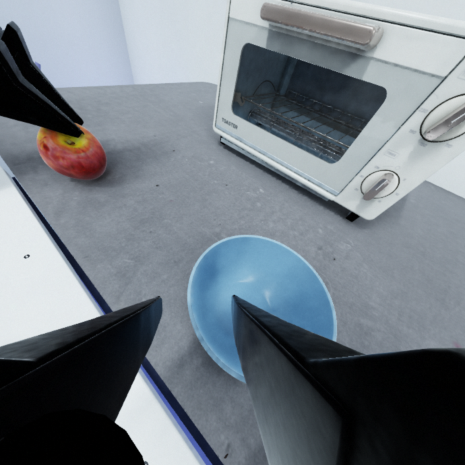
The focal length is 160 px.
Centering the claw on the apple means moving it 177 mm to the left and 136 mm up.
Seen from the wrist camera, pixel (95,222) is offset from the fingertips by 149 mm to the left.
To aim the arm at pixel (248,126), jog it 71 mm to the right and 236 mm up.
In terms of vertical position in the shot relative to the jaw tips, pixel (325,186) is further up.
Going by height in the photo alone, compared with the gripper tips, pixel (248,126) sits higher.
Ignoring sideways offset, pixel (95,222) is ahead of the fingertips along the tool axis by 133 mm.
